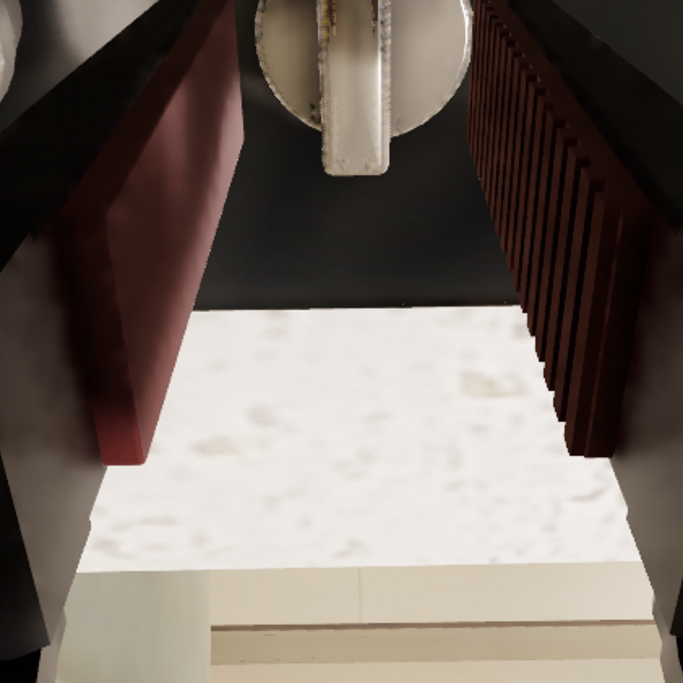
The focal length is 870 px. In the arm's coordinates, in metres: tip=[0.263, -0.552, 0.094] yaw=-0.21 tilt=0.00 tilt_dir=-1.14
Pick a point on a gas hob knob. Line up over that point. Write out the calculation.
Gas hob knob: at (373, 65)
Spot straight below the gripper: (353, 25)
Error right in the image ~ 0.003 m
Error up in the image ~ -0.006 m
Image right, in the arm's axes = (cos(yaw), sin(yaw)) = (cos(-0.21), sin(-0.21)) = (0.978, -0.208)
Image up, in the arm's axes = (-sin(yaw), cos(yaw)) = (0.208, 0.978)
Move = error right * image right + error up * image up = 0.003 * (0.978, -0.208) + (-0.006) * (0.208, 0.978) = (0.002, -0.006) m
New position = tip + move = (0.263, -0.552) + (0.002, -0.006) = (0.265, -0.558) m
Distance to move = sqrt(0.002**2 + (-0.006)**2) = 0.006 m
Lined up before the move (within 0.02 m)? 0.006 < 0.02, so yes
